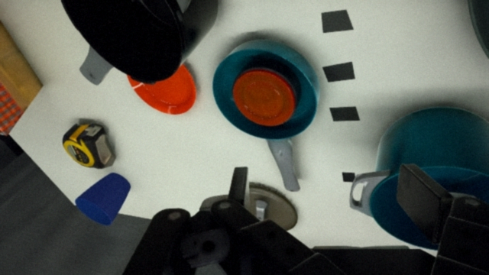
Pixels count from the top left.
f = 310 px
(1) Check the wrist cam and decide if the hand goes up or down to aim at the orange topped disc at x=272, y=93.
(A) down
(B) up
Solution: B
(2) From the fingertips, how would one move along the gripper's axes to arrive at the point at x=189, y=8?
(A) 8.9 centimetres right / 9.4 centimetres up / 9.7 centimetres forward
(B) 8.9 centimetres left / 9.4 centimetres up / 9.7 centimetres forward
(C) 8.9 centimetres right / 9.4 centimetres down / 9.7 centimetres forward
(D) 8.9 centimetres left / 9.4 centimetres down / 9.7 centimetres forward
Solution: B
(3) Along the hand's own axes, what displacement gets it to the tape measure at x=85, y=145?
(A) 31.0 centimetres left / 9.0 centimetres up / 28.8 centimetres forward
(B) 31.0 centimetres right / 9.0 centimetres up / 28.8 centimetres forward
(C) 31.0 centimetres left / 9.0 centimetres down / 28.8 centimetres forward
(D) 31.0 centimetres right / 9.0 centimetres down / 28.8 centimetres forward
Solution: C
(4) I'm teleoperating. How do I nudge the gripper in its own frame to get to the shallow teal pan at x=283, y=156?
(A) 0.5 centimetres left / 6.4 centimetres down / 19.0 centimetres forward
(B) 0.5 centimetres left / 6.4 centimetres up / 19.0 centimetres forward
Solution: A
